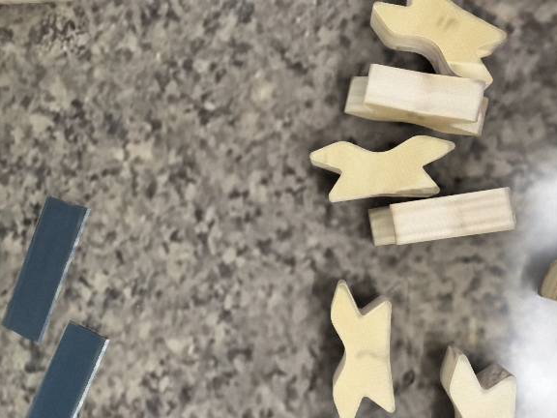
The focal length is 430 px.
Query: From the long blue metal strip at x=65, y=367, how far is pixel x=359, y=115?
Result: Around 0.192 metres.
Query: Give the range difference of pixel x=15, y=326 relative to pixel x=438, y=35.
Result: Around 0.034 metres.
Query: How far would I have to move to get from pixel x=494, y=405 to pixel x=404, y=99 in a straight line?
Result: Around 0.128 metres.
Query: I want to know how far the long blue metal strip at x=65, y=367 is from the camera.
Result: Around 0.212 metres.
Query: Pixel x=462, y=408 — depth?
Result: Around 0.174 metres.
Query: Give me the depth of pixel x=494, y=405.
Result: Around 0.173 metres.
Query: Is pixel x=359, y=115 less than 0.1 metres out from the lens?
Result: No.
